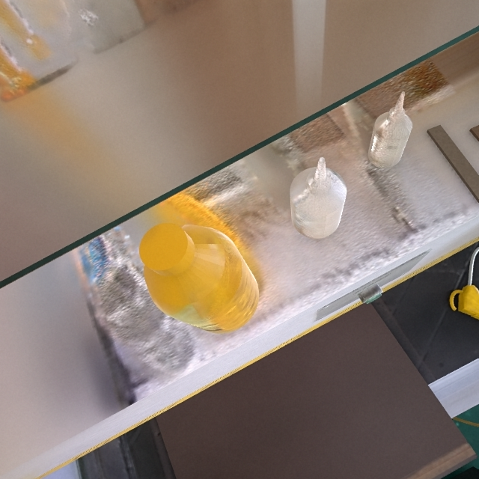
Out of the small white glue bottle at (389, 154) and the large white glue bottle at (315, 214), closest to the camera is the large white glue bottle.
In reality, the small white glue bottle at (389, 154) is 0.036 m wide.
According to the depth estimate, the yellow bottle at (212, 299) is 0.242 m from the camera.
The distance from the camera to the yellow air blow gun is 0.714 m.
